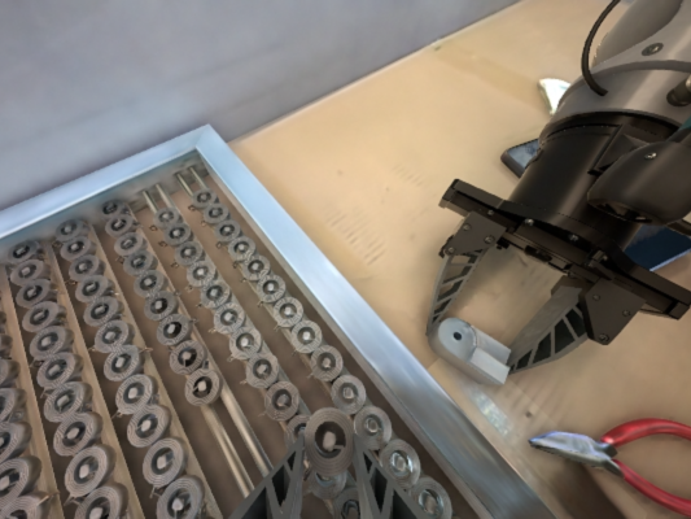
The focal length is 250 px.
the steel tray @ (344, 315) range from camera ... 16.6 cm
the grey spiral spring @ (319, 449) or the metal spiral spring @ (56, 409) in front ... The grey spiral spring
depth at the point at (634, 36) ... 17.6 cm
farther one between the point at (148, 186) and the point at (442, 330) ... The point at (148, 186)
estimated 3D distance, the steel tray @ (344, 315) to the metal spiral spring @ (56, 409) ... 18.1 cm
camera depth of the point at (528, 234) ... 16.7 cm
distance camera to the point at (589, 165) ... 15.2 cm
